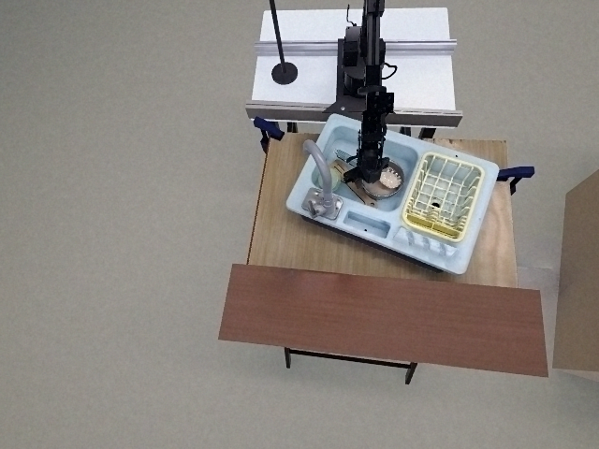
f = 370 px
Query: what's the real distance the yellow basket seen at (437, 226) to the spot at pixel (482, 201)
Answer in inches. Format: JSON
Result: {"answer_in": 4.2}
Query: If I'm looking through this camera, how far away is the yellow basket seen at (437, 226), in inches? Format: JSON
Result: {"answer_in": 30.5}
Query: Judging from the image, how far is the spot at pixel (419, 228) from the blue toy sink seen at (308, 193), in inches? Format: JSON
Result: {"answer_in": 9.6}
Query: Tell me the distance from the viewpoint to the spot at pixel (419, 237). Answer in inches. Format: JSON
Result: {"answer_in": 29.1}
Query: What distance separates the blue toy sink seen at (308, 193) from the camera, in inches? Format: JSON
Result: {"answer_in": 31.9}
